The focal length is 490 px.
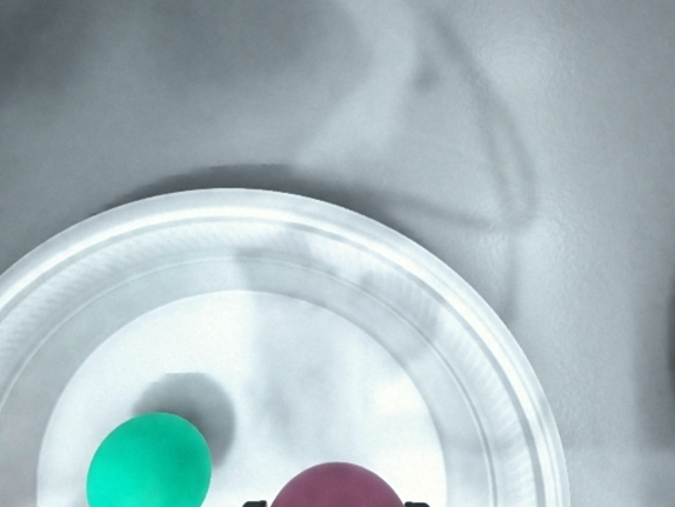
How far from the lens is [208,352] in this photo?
0.605 feet

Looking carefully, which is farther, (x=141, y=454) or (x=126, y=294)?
(x=126, y=294)

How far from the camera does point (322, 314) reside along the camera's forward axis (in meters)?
0.184

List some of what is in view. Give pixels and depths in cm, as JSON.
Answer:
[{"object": "green ball", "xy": [161, 469], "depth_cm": 15.1}]

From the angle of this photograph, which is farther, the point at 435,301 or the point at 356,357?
the point at 356,357

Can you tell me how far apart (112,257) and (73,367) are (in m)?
0.051

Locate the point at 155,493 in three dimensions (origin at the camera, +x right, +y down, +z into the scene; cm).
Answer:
(-5.5, 7.3, 14.8)

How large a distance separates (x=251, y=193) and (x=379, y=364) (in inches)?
3.14

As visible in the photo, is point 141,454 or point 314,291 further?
point 314,291

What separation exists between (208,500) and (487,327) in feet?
0.404

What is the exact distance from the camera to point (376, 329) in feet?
0.594

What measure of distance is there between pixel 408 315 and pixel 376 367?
0.028 meters

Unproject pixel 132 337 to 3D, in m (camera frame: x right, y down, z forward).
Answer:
(-0.078, 0.032, 0.183)

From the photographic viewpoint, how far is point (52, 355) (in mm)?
174

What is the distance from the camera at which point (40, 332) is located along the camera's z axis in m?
0.167

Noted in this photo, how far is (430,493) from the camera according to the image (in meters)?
0.188

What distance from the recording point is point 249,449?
0.612 ft

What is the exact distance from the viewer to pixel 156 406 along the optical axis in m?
0.185
